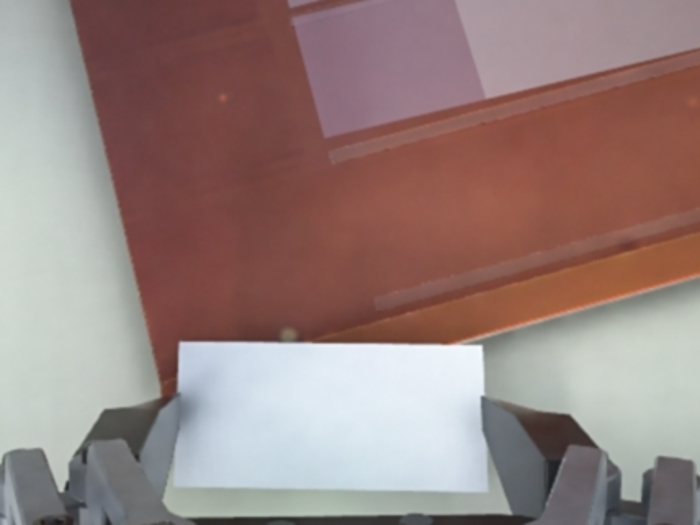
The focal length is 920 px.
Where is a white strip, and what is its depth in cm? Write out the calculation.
Location: (233, 388)
Edge pixels: (180, 413), (480, 418)
Apparent span = √((480 - 180)² + (418 - 413)²) = 300 px
True span ≈ 7.3 cm
Depth = focal length × true span / apparent span = 920 × 7.3 / 300 = 22.4 cm
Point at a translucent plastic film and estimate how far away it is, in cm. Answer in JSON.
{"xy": [442, 43], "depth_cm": 27.8}
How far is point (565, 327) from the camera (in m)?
0.272
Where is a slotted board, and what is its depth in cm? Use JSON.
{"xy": [579, 236], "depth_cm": 26.5}
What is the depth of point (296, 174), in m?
0.272
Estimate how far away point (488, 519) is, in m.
0.137
